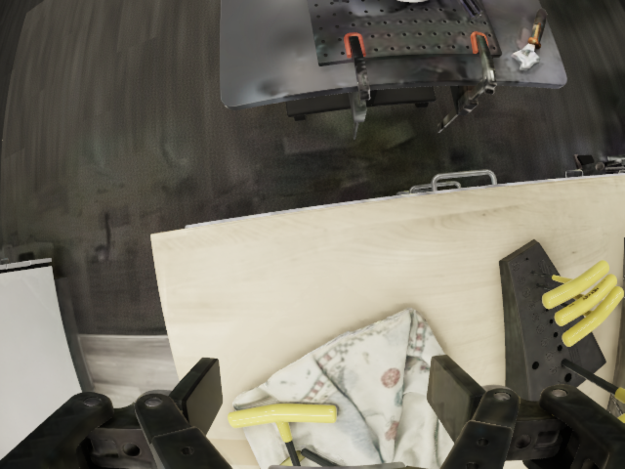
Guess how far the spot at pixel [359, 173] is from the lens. about 1.194 meters
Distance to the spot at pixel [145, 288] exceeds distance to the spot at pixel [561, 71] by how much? about 0.867 meters
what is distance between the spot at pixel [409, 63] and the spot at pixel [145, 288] about 1.320 meters
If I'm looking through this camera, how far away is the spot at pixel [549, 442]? about 0.064 meters
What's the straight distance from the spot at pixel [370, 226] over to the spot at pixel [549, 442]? about 0.273 meters
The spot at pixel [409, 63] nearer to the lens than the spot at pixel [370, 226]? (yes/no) no
